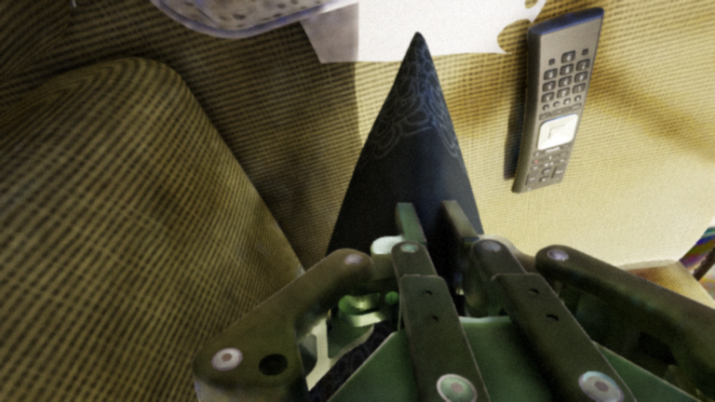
Depth of the point at (390, 386) from the viewer? Give it in mm. Answer in a sentence.
Answer:
That's 78 mm.
What's the z-distance of the point at (484, 180) from the camera? Give it in mm. Answer in a sentence.
Answer:
The camera is 447 mm from the point at (484, 180).
Guess how far the tv remote at (556, 74) is from the lens. Give it in mm. Tell me briefly.
Answer:
About 316 mm from the camera.
State how much farther from the camera the point at (537, 156) is than the point at (476, 382). Give it in mm. Answer in a sentence.
Answer:
My estimate is 317 mm.
distance camera the point at (247, 18)
Give it in mm. Tell me briefly.
Answer:
171 mm, roughly.
How far back from the lens is the point at (410, 269)? Give it in mm. Tell me briefly.
Answer:
Maybe 111 mm.
Camera-to-point at (25, 236) range? Give it in mm. Answer in a sentence.
Answer:
The depth is 191 mm.
